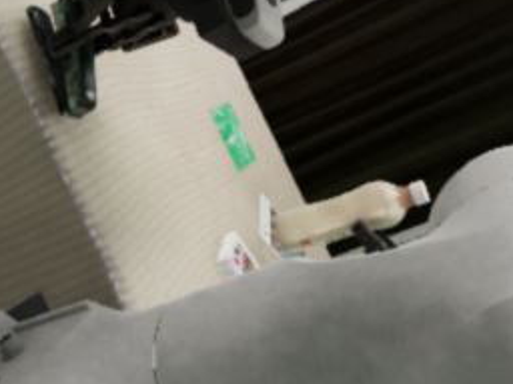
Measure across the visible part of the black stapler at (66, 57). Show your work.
True span ~ 4.9 cm
Edges: (44, 65), (93, 49)
Span in pixels = sqrt((93 - 44)**2 + (65 - 49)**2) = 52 px
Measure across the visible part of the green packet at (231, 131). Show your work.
True span ~ 9.7 cm
Edges: (219, 106), (247, 165)
Span in pixels = sqrt((247 - 219)**2 + (165 - 106)**2) = 65 px
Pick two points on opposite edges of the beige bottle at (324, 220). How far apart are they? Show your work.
True span ~ 19.6 cm
Edges: (276, 234), (411, 196)
Span in pixels = sqrt((411 - 276)**2 + (234 - 196)**2) = 140 px
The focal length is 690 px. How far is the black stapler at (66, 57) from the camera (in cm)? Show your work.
Depth = focal length * true span / span in pixels = 690 * 4.9 / 52 = 65.0 cm
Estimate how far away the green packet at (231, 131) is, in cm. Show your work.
Depth = focal length * true span / span in pixels = 690 * 9.7 / 65 = 103.0 cm
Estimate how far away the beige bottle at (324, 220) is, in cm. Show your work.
Depth = focal length * true span / span in pixels = 690 * 19.6 / 140 = 96.6 cm
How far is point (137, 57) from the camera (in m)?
0.86
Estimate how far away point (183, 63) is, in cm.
98.2
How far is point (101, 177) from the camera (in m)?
0.68
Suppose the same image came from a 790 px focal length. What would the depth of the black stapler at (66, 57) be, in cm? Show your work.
Depth = focal length * true span / span in pixels = 790 * 4.9 / 52 = 74.4 cm
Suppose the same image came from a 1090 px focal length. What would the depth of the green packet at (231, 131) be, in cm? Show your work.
Depth = focal length * true span / span in pixels = 1090 * 9.7 / 65 = 162.7 cm
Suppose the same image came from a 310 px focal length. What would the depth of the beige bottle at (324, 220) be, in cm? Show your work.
Depth = focal length * true span / span in pixels = 310 * 19.6 / 140 = 43.4 cm
